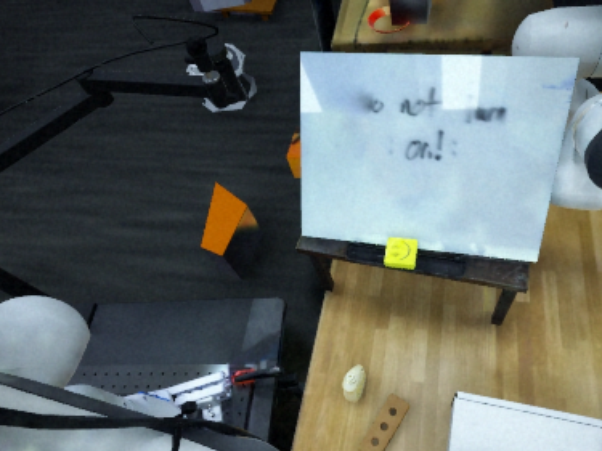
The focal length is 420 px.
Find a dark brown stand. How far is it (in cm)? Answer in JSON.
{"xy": [498, 278], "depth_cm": 67.6}
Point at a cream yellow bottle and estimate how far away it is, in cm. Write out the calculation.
Position in the image: (353, 390)
Edge pixels: (348, 399), (360, 364)
Apparent span = √((360 - 348)² + (399 - 364)²) = 37 px
True span ≈ 6.6 cm
Depth = focal length · true span / apparent span = 420 · 6.6 / 37 = 74.9 cm
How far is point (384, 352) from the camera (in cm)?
84.2
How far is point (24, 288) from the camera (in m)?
0.82
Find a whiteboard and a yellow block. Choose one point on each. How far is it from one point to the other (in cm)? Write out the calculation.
Whiteboard: pixel (437, 156), depth ≈ 65.6 cm
Yellow block: pixel (403, 254), depth ≈ 68.6 cm
Gap across the image ≈ 16.0 cm
Depth gap = 68.6 - 65.6 = 3.0 cm
Distance = √(gap across the image² + depth gap²) = √(16.0² + 3.0²) = 16.3 cm
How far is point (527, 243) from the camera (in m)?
0.67
